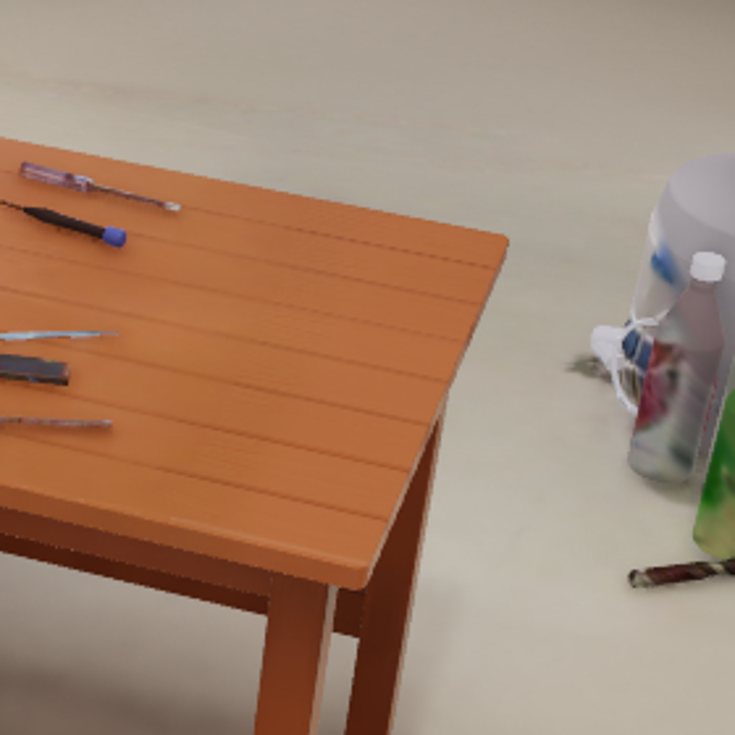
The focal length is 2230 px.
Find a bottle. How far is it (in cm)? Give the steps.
Location: (670, 455)
Endpoints: (657, 482), (709, 252)
Size in pixels = √((709 - 657)² + (482 - 252)²) = 236 px
Actual size ≈ 23.2 cm
Distance = focal length × actual size / size in pixels = 2230 × 23.2 / 236 = 219.2 cm
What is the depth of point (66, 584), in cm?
200.9
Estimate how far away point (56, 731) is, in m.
1.84
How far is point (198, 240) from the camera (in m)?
1.59
